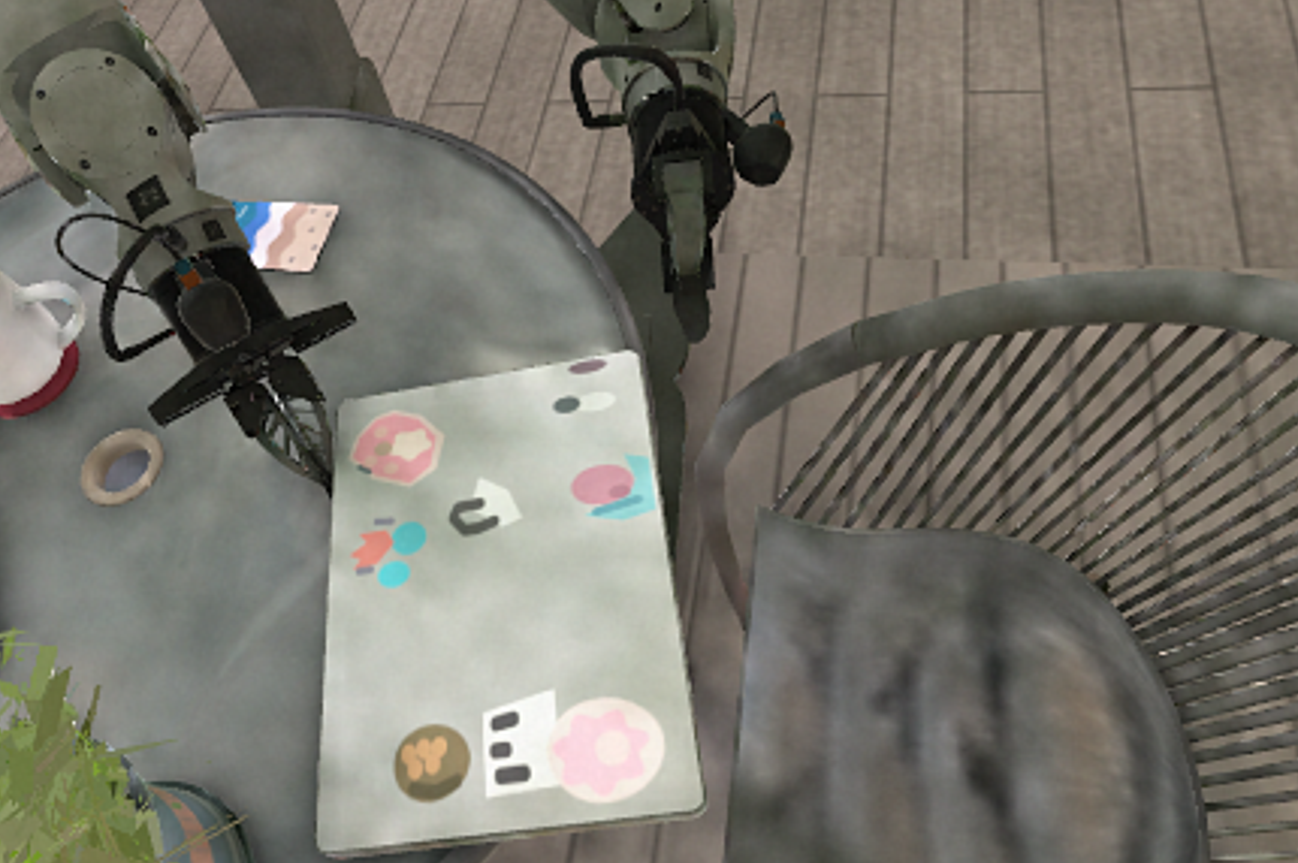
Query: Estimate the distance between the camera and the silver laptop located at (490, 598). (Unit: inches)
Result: 21.5 in
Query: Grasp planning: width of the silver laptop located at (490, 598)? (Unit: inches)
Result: 8.7 in
